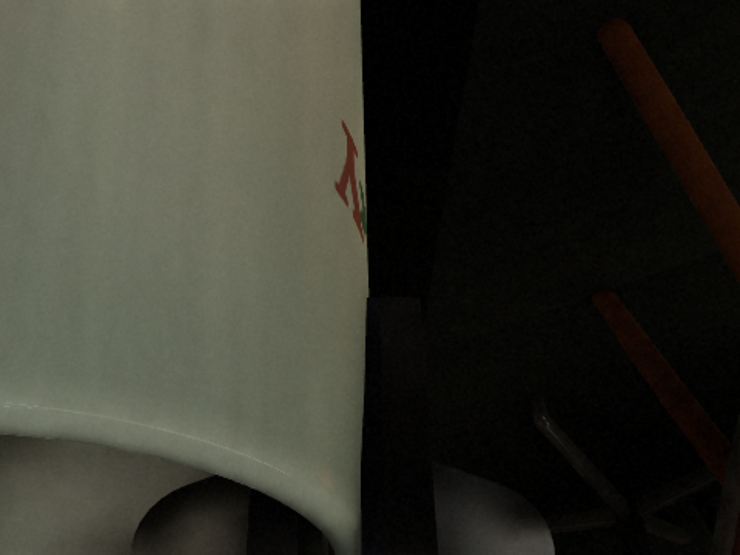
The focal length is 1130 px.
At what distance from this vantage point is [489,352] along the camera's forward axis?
1784 millimetres

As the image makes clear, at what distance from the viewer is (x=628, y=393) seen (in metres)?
1.931

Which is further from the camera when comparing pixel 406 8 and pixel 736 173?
pixel 736 173

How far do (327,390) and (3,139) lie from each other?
0.128 feet

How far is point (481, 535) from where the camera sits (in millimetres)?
115

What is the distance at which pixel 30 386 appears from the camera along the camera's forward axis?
89 millimetres

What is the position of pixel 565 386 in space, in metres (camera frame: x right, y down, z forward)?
(0.326, 0.182, 1.892)

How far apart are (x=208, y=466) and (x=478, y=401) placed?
6.025 feet

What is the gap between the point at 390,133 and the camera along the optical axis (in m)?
0.238

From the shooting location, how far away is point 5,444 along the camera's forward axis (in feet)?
0.576

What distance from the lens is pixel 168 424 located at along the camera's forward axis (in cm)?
9.4

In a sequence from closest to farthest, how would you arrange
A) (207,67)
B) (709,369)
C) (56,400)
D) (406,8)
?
(56,400) → (207,67) → (406,8) → (709,369)

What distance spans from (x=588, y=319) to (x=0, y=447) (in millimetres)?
1604

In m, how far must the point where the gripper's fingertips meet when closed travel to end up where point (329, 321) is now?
0.027

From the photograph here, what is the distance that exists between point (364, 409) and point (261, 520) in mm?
18

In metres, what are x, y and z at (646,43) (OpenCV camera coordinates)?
(0.310, -0.262, 1.271)

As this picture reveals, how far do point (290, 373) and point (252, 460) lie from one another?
0.44 inches

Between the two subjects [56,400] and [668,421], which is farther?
[668,421]

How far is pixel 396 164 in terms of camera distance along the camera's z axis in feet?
0.806

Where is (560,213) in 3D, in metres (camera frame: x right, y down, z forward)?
(0.254, -0.085, 1.510)

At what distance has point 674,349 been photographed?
1.822 metres

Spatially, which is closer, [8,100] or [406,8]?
[8,100]

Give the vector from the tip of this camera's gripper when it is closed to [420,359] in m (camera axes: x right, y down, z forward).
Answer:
(0.009, 0.000, -0.015)

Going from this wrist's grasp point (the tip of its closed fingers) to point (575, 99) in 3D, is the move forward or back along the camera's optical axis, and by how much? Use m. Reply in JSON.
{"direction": "forward", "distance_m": 1.191}

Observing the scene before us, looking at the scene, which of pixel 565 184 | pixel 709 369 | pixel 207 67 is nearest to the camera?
pixel 207 67

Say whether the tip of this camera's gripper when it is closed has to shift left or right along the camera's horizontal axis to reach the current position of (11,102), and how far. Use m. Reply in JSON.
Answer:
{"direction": "left", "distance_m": 0.029}

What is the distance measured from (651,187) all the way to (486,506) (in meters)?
1.415
